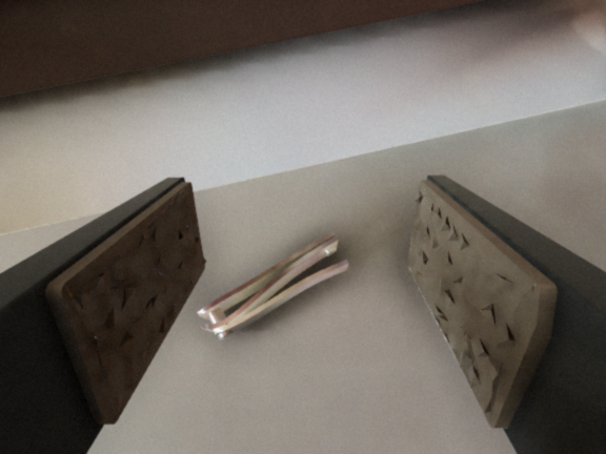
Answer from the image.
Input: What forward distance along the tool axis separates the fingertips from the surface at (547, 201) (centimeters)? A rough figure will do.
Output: 3 centimeters
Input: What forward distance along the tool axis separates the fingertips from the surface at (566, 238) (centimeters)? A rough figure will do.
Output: 2 centimeters
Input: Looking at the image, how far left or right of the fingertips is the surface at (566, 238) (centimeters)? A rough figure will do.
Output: 8 centimeters right
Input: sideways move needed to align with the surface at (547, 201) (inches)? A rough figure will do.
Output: 3 inches right
